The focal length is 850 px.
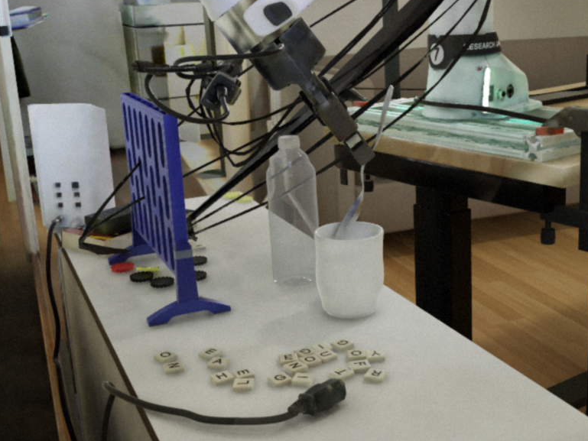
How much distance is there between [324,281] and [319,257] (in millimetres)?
29

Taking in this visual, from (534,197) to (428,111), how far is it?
278 mm

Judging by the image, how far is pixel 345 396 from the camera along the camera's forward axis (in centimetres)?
81.8

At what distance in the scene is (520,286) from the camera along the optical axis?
2815 mm

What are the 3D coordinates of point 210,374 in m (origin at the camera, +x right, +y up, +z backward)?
(-0.086, -0.158, -0.883)

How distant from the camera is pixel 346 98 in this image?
171.9 cm

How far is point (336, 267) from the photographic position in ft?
3.220

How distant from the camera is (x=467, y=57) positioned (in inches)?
56.10

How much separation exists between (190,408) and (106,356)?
0.999ft

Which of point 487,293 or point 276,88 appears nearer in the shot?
point 276,88

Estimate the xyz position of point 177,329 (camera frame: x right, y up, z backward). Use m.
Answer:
(-0.136, -0.128, -1.003)

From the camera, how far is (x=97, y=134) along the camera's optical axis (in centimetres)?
141.3

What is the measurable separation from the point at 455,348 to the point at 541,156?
47.2cm

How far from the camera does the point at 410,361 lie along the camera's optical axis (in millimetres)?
884

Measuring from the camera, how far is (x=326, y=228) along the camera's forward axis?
3.392ft

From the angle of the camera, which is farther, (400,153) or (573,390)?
(573,390)

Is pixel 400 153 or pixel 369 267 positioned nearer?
pixel 369 267
